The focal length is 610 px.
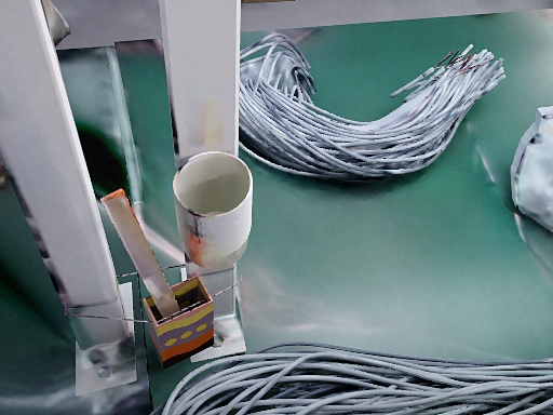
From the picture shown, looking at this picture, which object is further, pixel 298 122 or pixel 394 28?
pixel 394 28

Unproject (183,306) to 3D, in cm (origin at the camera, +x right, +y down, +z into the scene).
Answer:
(-11.8, 12.5, 77.4)

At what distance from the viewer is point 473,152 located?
1074mm

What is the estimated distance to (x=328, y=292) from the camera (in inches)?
34.73

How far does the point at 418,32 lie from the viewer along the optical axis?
1.271m

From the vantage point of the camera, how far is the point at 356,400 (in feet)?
2.452

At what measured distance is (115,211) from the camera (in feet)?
2.021

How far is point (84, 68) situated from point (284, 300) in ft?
1.935

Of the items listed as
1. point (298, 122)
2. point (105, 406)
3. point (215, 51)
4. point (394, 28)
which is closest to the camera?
point (215, 51)

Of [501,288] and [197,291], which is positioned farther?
[501,288]

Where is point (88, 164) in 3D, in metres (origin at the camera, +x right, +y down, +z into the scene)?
(-0.304, -0.069, 0.990)

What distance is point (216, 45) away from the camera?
1.594ft

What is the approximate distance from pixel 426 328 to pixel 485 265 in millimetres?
153

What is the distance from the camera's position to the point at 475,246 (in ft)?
3.121

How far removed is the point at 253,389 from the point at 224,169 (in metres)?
0.301

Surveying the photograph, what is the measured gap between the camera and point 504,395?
29.51 inches

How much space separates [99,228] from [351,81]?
680 mm
